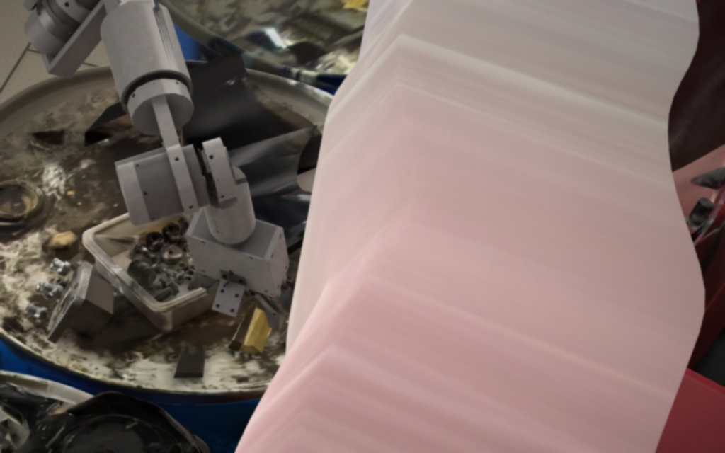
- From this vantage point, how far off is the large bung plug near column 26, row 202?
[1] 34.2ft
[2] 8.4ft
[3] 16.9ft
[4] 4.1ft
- 2
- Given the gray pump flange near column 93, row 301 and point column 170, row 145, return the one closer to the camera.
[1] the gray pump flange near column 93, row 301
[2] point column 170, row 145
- 2
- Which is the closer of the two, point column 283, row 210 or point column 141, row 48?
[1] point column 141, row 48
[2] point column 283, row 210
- 1
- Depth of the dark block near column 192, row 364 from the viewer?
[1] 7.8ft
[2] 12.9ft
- 1
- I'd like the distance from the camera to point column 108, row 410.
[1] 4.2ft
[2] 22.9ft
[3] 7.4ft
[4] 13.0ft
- 3
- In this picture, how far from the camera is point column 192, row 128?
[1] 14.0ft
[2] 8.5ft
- 2
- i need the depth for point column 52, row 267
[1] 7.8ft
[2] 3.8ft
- 1
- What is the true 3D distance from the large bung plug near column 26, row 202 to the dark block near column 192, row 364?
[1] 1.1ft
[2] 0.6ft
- 1
